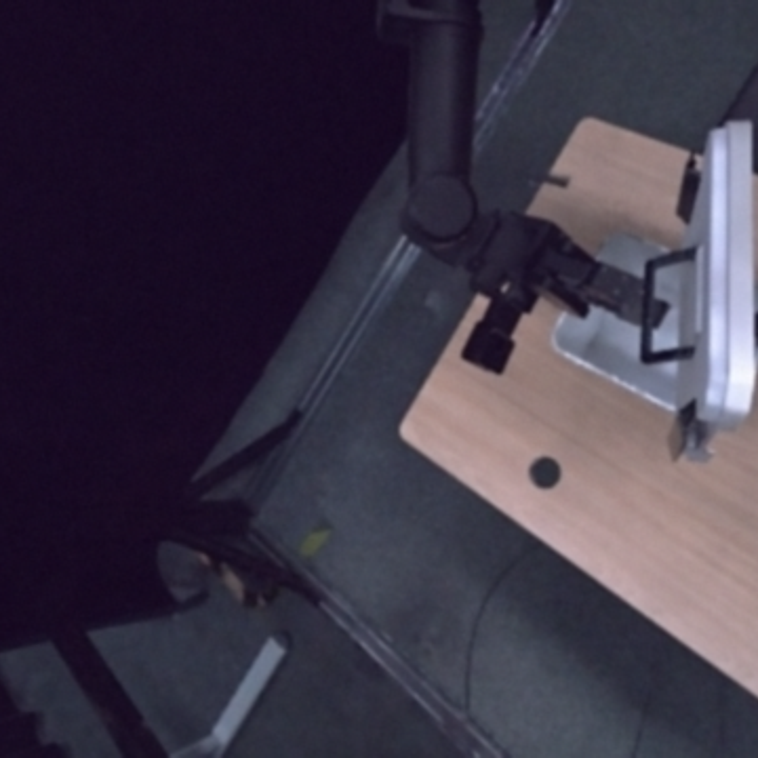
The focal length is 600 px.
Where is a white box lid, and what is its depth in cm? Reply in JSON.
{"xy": [723, 304], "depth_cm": 41.1}
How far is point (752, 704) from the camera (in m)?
1.26
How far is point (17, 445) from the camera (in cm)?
152.5
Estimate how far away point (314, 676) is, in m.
1.71
